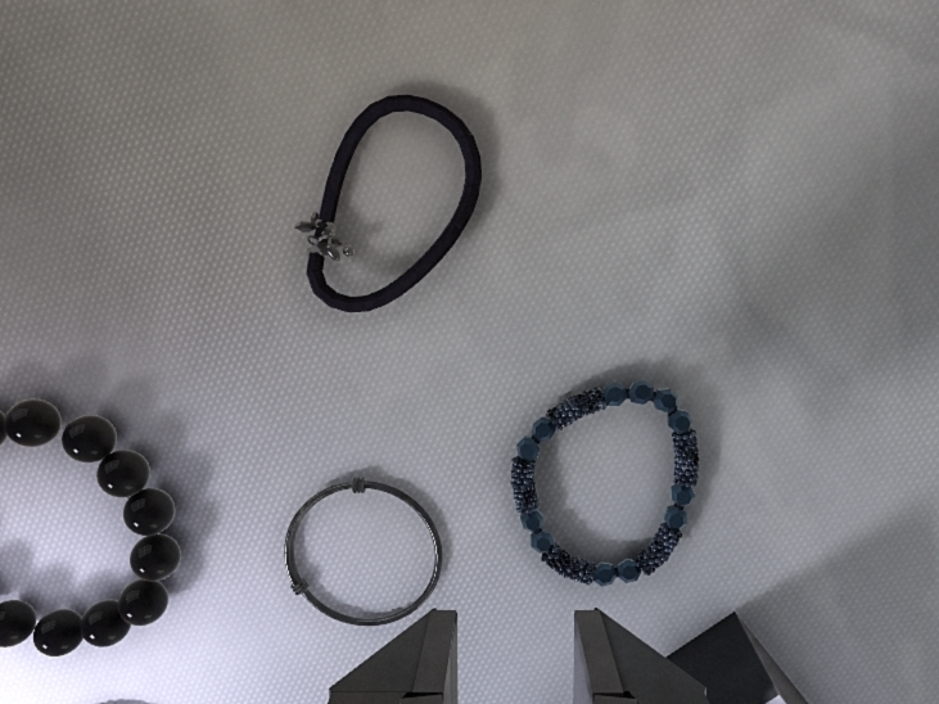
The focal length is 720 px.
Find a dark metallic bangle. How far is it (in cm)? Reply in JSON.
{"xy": [306, 506], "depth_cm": 23.1}
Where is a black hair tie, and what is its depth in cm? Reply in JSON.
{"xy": [328, 294], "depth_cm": 20.9}
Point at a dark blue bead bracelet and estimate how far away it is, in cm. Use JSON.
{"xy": [676, 415], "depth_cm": 21.9}
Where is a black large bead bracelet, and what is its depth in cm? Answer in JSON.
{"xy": [139, 509], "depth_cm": 22.2}
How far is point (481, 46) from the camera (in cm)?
20.5
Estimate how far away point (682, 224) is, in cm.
21.4
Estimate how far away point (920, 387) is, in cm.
22.2
